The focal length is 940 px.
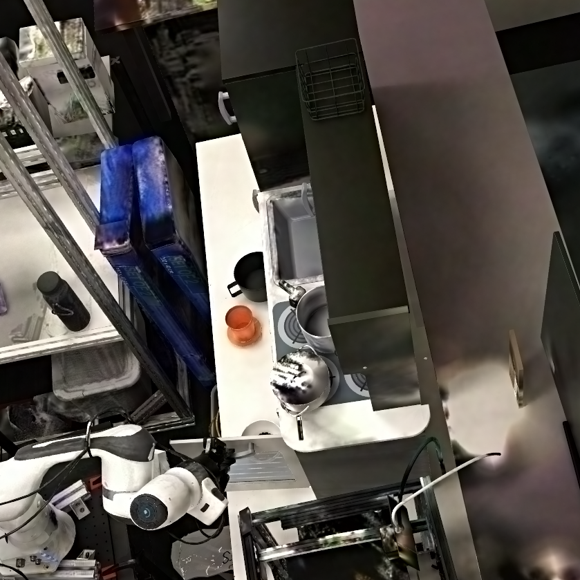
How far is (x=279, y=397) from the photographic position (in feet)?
6.168

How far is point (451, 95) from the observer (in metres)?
2.327

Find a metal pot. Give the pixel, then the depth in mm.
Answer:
(307,381), 1882 mm

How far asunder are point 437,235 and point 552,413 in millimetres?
483

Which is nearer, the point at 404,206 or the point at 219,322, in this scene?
the point at 404,206

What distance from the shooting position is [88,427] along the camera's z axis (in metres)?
1.754

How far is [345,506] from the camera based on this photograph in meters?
1.844

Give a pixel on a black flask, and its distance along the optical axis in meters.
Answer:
[65,312], 2.786 meters

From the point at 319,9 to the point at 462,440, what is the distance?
92.4cm

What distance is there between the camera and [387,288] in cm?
158.7

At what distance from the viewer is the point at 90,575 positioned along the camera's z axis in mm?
2380

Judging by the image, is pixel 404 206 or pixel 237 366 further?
pixel 237 366

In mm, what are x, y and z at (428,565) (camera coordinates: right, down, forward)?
(328, 650, 2233)

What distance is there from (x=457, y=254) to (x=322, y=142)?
490mm

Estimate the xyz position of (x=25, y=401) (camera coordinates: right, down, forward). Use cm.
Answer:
(-103.4, 43.6, 366.2)

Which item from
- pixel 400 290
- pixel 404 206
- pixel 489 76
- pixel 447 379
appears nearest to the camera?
pixel 400 290

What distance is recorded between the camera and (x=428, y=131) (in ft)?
7.489

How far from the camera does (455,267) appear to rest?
6.822 ft

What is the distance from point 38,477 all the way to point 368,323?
0.691m
